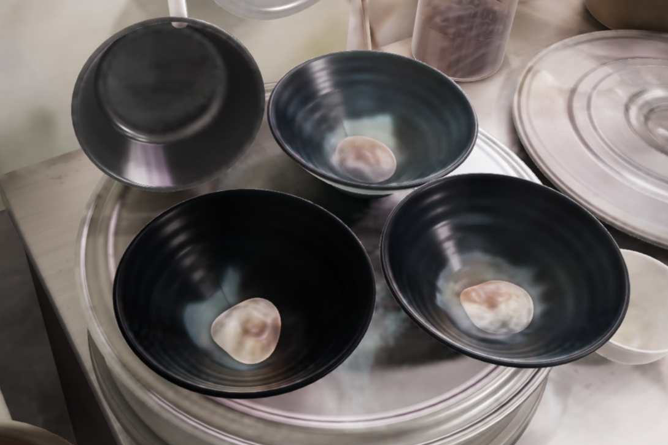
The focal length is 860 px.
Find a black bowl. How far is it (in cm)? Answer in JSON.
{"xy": [235, 271], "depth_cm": 67.9}
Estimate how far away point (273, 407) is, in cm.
62.0
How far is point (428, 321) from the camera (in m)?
0.63
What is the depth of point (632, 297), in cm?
81.4
